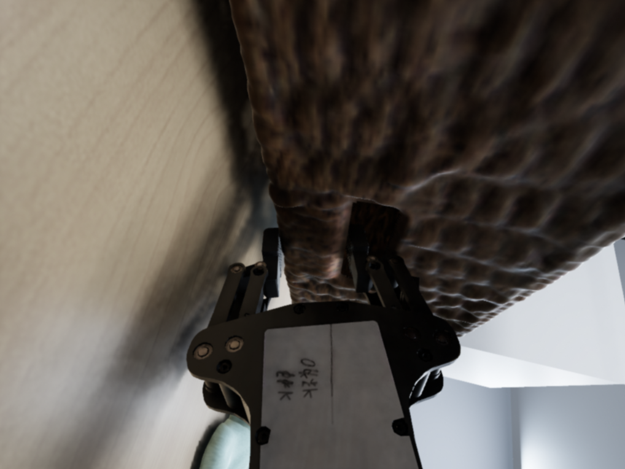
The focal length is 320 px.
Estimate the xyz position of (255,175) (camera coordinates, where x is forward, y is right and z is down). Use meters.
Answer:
(0.154, -0.028, -0.029)

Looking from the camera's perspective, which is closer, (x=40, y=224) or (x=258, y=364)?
(x=40, y=224)

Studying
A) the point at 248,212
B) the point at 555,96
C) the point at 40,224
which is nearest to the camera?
the point at 40,224

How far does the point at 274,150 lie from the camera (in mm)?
105

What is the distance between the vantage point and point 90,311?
67 mm

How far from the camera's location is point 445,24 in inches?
2.62

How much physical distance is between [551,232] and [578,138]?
40mm

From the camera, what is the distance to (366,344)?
0.346 feet

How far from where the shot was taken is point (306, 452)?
8.2cm

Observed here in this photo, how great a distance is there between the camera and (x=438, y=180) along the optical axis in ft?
0.343

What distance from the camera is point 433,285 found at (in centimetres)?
16.2

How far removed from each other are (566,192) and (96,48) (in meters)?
0.122

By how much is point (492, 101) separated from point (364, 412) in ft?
0.292

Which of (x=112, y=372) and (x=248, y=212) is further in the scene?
(x=248, y=212)

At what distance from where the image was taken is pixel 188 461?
14.6 cm

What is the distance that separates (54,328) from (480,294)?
16.0cm

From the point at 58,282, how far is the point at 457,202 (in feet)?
0.365

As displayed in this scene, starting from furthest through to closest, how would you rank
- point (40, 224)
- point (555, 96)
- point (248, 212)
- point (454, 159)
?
point (248, 212) > point (454, 159) > point (555, 96) > point (40, 224)

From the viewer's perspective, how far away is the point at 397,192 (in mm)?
108

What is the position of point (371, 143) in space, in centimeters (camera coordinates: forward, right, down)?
(9.6, 1.8, -2.7)

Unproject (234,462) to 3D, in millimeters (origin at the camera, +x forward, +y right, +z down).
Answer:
(176, -43, 126)

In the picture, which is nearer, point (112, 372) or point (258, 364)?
point (112, 372)
